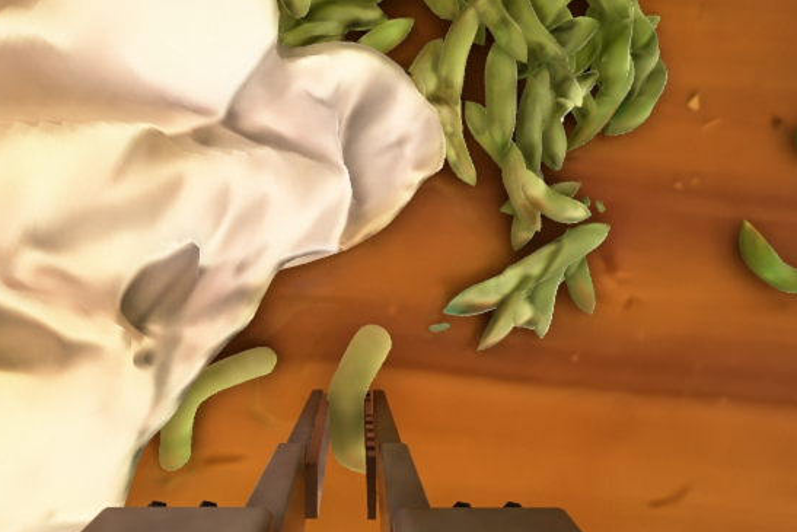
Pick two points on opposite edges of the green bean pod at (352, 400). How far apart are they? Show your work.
Physical span: about 4.8 cm
Edges: (340, 463), (368, 325)
Span in the image = sqrt((368 - 340)^2 + (463 - 325)^2) = 141 px
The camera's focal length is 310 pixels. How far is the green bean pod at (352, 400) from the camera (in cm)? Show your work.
Distance from the camera = focal length * physical span / span in the image = 310 * 4.8 / 141 = 10.6 cm
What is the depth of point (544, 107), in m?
0.123
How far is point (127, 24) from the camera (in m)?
0.079
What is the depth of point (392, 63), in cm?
11.7
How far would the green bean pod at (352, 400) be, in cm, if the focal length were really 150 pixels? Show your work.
Distance from the camera = focal length * physical span / span in the image = 150 * 4.8 / 141 = 5.1 cm
